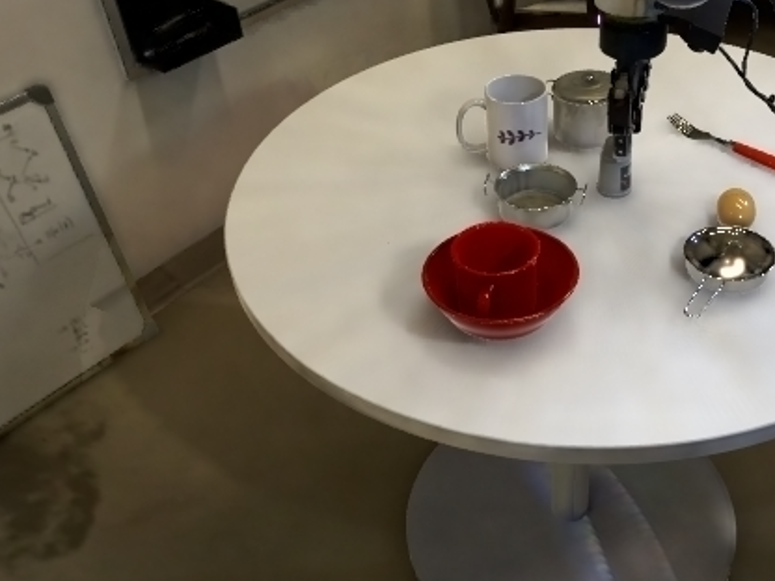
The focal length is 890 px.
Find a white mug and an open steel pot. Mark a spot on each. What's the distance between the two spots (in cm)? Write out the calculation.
White mug: at (515, 120), depth: about 111.2 cm
Open steel pot: at (528, 185), depth: about 112.0 cm
Offset across the image: about 8.2 cm
Depth offset = 112.0 - 111.2 = 0.8 cm
Distance = sqrt(offset across the image^2 + depth offset^2) = sqrt(8.2^2 + 0.8^2) = 8.2 cm
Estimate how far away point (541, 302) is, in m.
0.962
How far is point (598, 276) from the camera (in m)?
0.998
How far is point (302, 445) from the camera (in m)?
1.796
